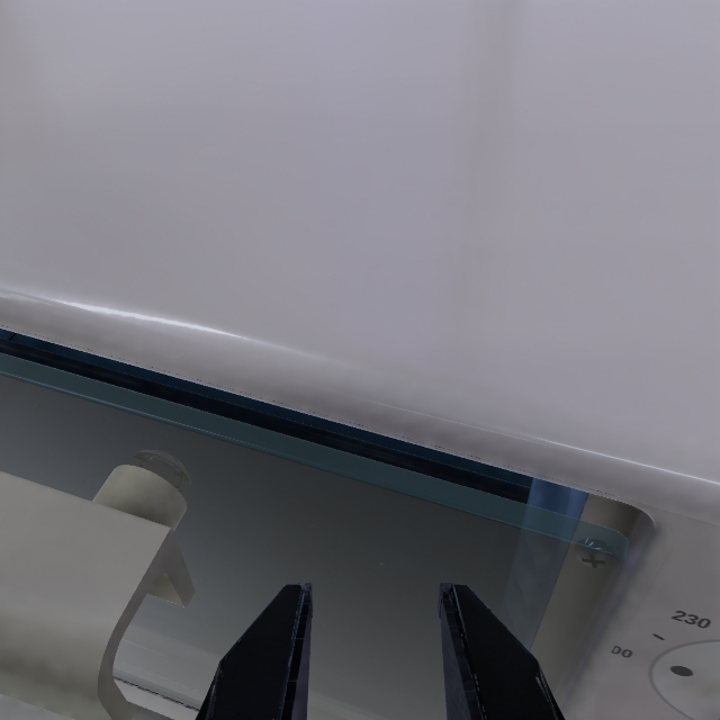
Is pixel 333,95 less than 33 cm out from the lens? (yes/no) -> yes
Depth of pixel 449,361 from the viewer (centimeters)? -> 9.8 cm
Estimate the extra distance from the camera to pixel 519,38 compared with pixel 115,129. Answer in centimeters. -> 2.2 cm
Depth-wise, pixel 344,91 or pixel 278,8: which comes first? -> pixel 344,91
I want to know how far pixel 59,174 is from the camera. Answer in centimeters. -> 12.8 cm
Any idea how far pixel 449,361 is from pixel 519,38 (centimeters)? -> 9.3 cm
